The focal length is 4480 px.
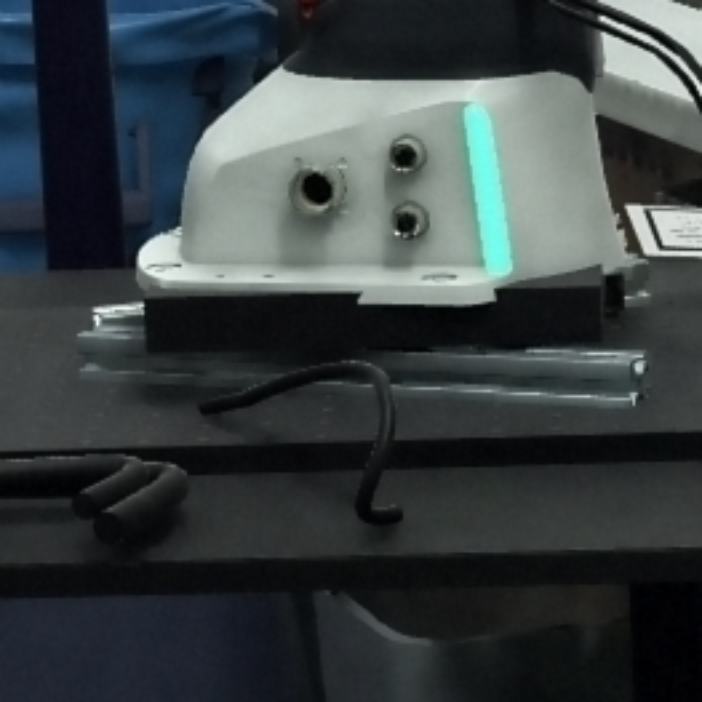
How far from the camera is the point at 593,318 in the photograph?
1.978 m

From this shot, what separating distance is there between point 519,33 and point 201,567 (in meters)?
0.328

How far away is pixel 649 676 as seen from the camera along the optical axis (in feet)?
6.730

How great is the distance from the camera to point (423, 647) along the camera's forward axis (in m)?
3.402

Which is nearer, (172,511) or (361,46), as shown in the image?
(172,511)

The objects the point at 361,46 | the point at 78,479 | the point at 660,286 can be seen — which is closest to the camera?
the point at 78,479

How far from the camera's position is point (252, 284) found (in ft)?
6.545

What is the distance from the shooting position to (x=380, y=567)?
70.26 inches

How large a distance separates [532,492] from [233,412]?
17.2 centimetres

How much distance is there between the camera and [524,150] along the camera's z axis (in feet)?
6.534

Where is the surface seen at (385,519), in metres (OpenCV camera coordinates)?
(0.014, 0.068, 1.814)

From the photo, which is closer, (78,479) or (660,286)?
(78,479)

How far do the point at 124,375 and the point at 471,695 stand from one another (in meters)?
1.400

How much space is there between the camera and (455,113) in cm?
198.0

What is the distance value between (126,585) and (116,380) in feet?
0.893

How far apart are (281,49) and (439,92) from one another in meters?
1.555

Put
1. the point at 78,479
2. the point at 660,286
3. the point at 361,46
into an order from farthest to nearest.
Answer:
the point at 660,286, the point at 361,46, the point at 78,479

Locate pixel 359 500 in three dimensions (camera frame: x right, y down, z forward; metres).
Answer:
(0.003, 0.060, 1.796)

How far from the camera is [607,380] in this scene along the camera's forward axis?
6.414ft

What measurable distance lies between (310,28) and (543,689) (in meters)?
1.473

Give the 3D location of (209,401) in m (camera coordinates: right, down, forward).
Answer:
(-0.062, 0.022, 1.962)

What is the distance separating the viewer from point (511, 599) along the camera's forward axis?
3.668 metres
